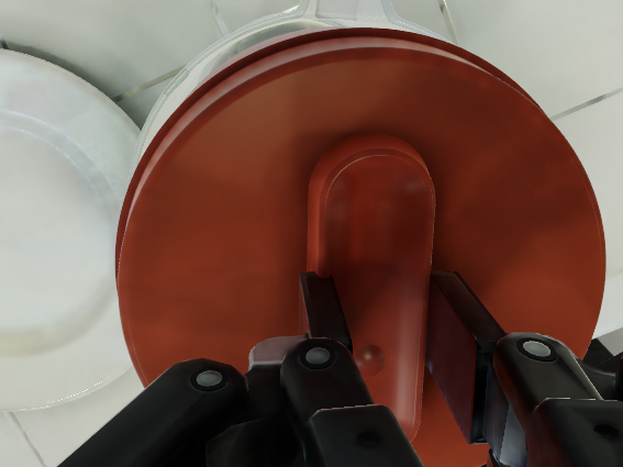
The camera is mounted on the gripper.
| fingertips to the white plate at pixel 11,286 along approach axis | 25.2 centimeters |
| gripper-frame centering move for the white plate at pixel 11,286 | 16.0 centimeters left, 10.0 centimeters down |
